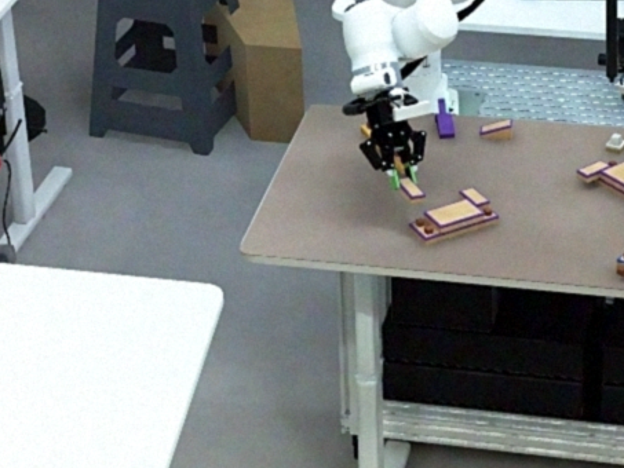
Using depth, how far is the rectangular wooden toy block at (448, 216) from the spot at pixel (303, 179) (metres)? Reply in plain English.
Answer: About 0.35 m, straight-line.
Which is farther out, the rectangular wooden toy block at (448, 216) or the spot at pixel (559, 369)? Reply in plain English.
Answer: The spot at pixel (559, 369) is the farther one.
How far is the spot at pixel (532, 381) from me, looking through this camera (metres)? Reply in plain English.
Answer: Close to 4.92 m.
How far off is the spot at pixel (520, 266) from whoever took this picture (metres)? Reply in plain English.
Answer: 4.14 m from the camera.
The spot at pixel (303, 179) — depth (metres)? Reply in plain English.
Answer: I'd estimate 4.44 m.
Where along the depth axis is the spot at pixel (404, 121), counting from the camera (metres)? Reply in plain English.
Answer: Close to 4.27 m.
